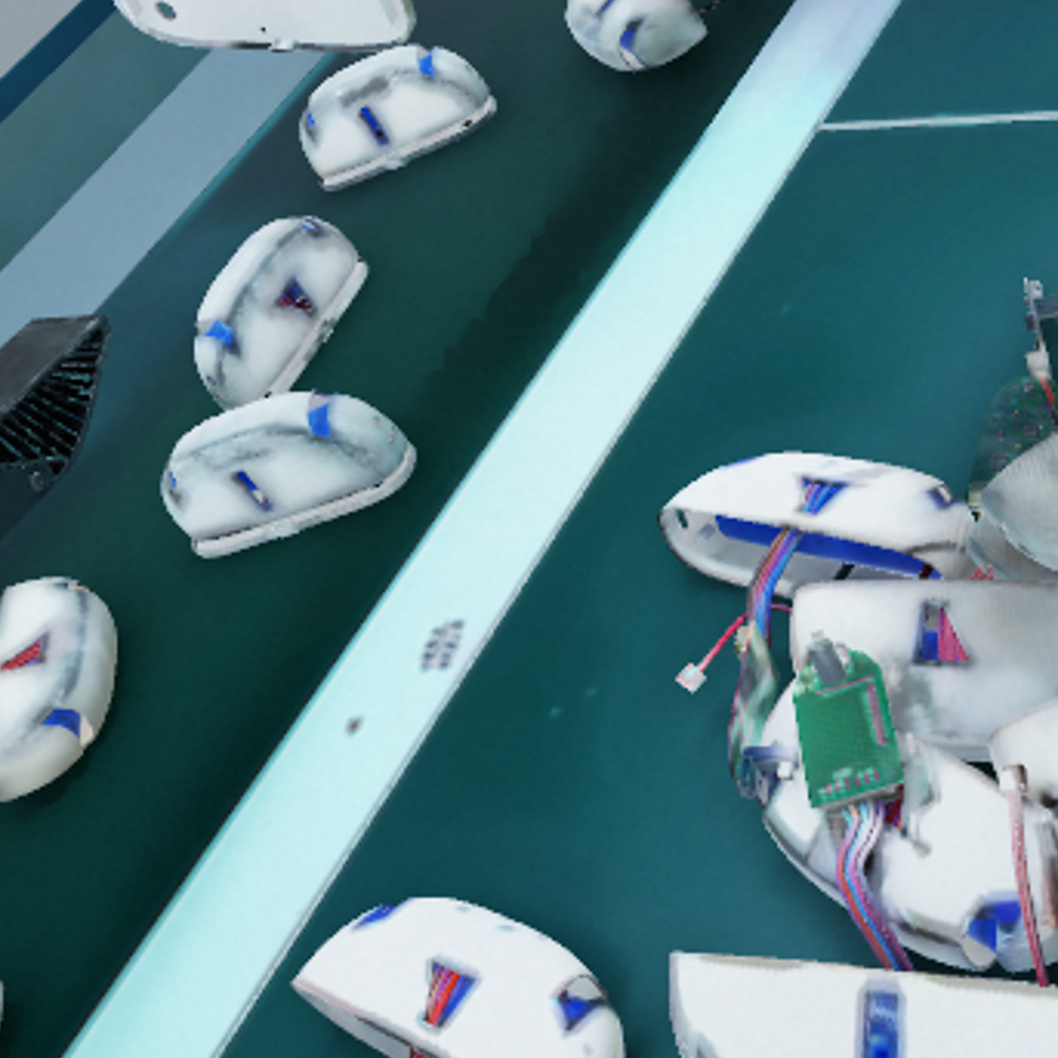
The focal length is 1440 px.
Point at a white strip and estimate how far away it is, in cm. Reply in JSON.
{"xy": [396, 683], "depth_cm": 45.8}
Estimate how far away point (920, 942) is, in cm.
30.6
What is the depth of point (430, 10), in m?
0.809
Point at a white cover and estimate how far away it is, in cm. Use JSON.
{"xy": [272, 1], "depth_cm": 40.9}
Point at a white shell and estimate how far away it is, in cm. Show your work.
Position in the image: (343, 430)
Edge pixels: (163, 495), (391, 419)
Span in the image = sqrt((391 - 163)**2 + (495 - 419)**2) = 240 px
Real span ~ 9.1 cm
Distance from the camera = focal length * real span / span in the image = 1440 * 9.1 / 240 = 54.6 cm
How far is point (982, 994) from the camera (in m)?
0.274
